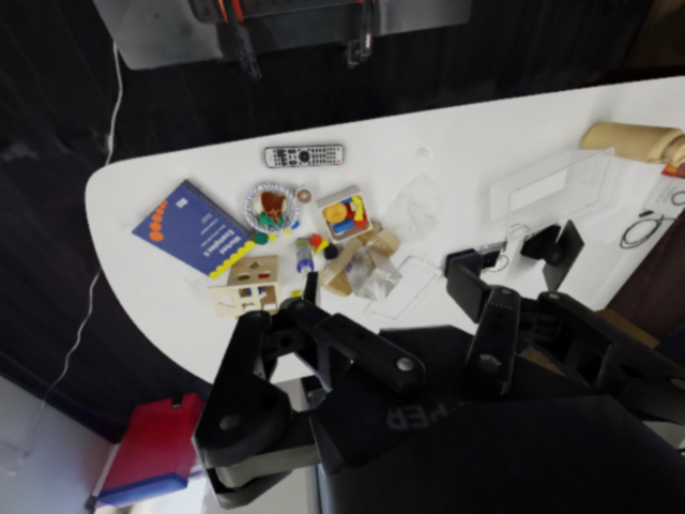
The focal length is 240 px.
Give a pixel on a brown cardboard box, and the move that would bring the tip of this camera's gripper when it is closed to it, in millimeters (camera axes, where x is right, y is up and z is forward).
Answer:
[341,286], offset (-28, -96, 710)

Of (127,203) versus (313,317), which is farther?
(127,203)

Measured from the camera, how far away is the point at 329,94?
48.29 inches

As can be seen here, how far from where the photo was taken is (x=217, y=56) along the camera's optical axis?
40.6 centimetres

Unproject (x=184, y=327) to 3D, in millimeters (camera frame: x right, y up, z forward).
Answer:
(-583, -259, 901)

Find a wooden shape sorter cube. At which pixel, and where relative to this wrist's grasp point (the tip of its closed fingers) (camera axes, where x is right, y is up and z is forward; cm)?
(237,298), offset (-33.5, -11.0, 54.2)

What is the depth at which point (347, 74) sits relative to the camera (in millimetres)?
1196

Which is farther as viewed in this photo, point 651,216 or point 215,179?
point 651,216

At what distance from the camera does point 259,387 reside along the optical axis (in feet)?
0.239

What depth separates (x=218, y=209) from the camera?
2.202 ft

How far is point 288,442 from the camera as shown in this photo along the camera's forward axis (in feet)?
0.216

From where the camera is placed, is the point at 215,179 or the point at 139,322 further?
the point at 139,322

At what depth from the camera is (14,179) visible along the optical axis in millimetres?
1149

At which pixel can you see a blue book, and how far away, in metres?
(188, 238), 0.666 metres

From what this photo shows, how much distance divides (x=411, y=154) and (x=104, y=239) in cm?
89.6

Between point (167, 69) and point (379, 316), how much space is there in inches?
55.65

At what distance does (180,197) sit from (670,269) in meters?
2.154

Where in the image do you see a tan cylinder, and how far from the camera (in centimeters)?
(632, 137), 69.4 centimeters

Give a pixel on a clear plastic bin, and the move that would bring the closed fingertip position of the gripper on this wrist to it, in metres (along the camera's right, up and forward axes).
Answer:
(522, 198), offset (0.638, 0.226, 0.726)

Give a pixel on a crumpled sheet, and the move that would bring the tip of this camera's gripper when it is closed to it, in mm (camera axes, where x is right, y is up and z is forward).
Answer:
[402, 218], offset (181, 141, 663)

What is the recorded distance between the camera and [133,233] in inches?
24.22

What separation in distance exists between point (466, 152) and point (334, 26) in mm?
524

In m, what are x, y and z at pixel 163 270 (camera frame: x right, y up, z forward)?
(-0.557, -0.042, 0.757)
